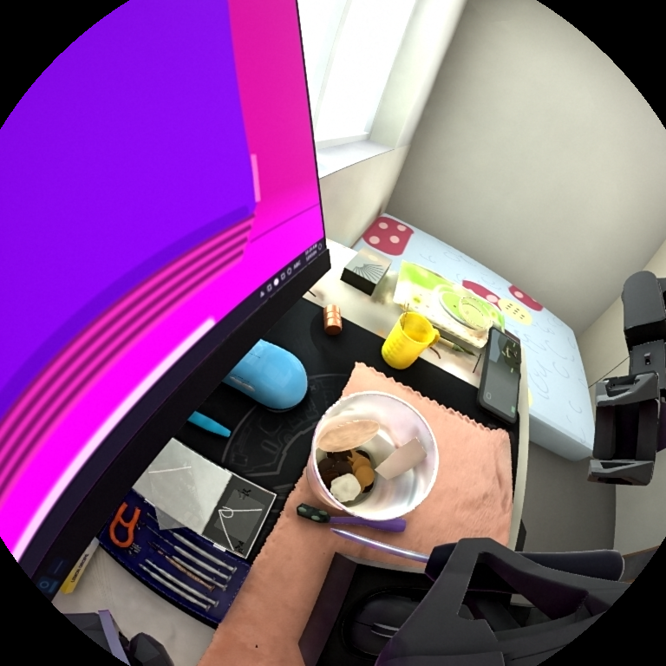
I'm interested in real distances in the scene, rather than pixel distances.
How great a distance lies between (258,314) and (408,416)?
0.136 metres

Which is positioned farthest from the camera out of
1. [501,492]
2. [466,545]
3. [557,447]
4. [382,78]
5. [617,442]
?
[557,447]

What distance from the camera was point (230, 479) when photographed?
210mm

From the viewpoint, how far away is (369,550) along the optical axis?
0.644 feet

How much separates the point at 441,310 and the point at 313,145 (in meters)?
0.313

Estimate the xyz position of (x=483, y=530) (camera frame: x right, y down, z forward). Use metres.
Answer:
(0.176, 0.231, 0.220)

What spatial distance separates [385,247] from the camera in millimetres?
1523

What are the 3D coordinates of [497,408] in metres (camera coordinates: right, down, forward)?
(0.233, 0.106, 0.322)

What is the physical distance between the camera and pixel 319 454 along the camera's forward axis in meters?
0.247

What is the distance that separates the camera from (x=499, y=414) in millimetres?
317

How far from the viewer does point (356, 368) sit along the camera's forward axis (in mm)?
322

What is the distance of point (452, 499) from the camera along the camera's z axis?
0.792 feet

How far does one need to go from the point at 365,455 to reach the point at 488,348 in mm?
270

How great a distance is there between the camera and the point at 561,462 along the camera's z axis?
1.102 m

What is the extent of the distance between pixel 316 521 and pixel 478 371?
0.316m

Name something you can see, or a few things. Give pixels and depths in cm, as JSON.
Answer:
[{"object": "frosted plastic cup", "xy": [375, 420], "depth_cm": 22.3}, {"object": "blue screwdriver case", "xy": [234, 589], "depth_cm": 14.7}, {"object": "smartphone", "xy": [501, 374], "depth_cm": 35.6}, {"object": "hinged plastic case", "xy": [242, 496], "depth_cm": 20.2}]

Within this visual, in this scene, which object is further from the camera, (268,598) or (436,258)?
(436,258)

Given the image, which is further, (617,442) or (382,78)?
(382,78)
